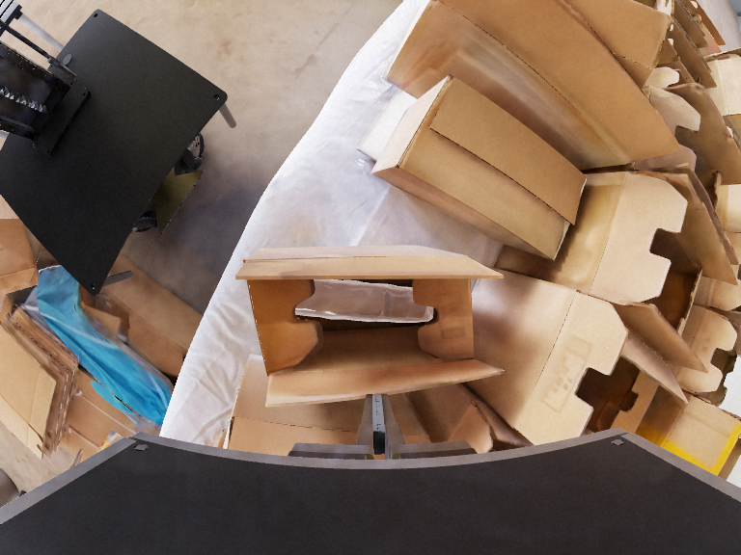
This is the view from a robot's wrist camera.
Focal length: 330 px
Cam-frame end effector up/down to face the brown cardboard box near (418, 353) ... up
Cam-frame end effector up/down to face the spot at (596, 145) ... up
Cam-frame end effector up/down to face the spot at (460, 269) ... up
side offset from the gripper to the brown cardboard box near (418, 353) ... right by 0.040 m
